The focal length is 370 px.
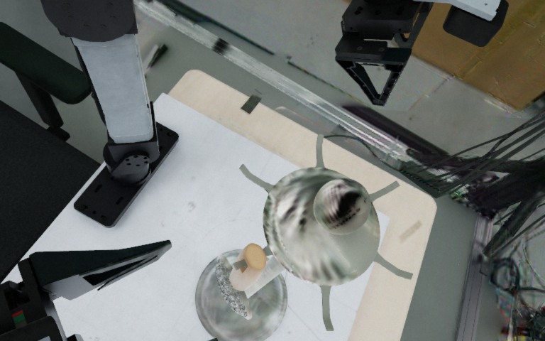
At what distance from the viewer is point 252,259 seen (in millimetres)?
223

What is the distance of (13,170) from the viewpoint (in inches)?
31.60

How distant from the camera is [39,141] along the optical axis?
2.771 feet

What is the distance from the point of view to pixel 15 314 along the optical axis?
0.196 m

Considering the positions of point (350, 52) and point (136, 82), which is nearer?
point (350, 52)

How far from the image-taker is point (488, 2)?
30.7cm

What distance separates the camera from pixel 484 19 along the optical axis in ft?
1.008

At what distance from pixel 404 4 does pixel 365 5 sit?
1.40 inches

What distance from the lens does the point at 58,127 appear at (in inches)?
36.74

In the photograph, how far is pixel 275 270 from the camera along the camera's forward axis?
0.360 meters

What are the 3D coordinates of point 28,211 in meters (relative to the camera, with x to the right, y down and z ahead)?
(-0.511, 0.086, 0.773)

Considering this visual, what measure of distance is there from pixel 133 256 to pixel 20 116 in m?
0.822

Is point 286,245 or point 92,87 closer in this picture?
point 286,245

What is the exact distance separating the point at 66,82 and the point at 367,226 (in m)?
0.672

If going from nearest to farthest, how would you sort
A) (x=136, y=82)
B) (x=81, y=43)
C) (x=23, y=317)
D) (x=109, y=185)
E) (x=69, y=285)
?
(x=23, y=317) → (x=69, y=285) → (x=81, y=43) → (x=136, y=82) → (x=109, y=185)

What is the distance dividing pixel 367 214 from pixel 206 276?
43.7cm

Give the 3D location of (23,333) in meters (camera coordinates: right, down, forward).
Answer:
(-0.097, 0.064, 0.144)
